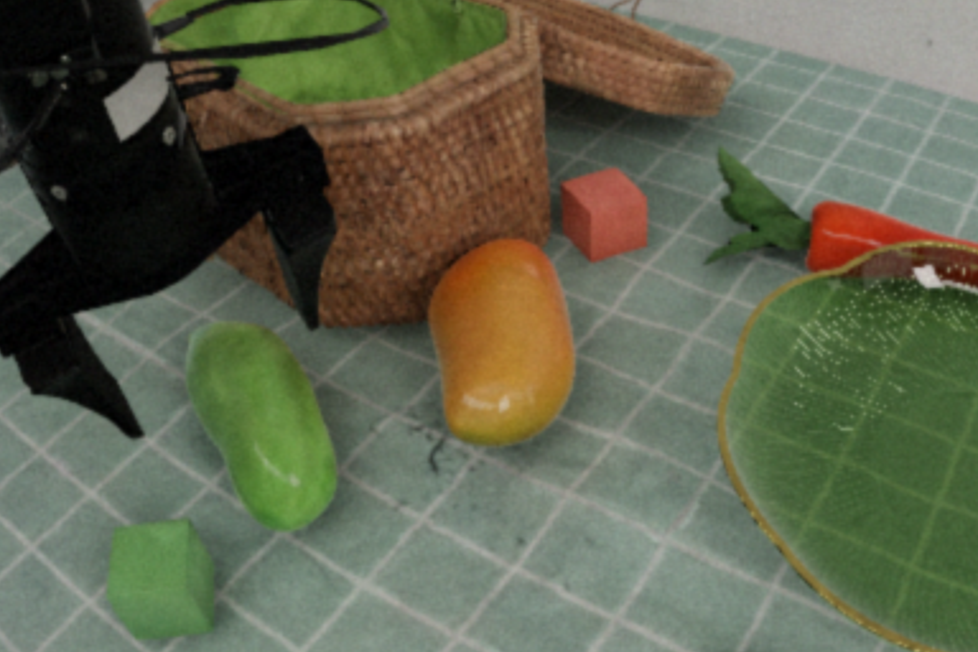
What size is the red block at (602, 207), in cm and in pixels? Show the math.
Real span ≈ 4.7 cm
Edge pixels: (592, 173), (616, 254)
Apparent span = √((616 − 592)² + (254 − 173)²) = 84 px
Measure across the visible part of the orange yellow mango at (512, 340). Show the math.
Real span ≈ 6.1 cm
Edge pixels: (435, 353), (572, 331)
Apparent span = √((572 − 435)² + (353 − 331)²) = 139 px
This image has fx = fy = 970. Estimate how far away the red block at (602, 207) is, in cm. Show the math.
Depth = focal length × real span / apparent span = 970 × 4.7 / 84 = 54.3 cm
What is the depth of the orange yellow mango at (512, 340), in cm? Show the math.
Depth = focal length × real span / apparent span = 970 × 6.1 / 139 = 42.6 cm
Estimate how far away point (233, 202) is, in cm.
33.7
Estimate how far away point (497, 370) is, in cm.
39.7
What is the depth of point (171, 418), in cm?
43.6
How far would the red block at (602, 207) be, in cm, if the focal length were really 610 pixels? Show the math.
Depth = focal length × real span / apparent span = 610 × 4.7 / 84 = 34.1 cm
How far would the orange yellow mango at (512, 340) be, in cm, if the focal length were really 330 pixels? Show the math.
Depth = focal length × real span / apparent span = 330 × 6.1 / 139 = 14.5 cm
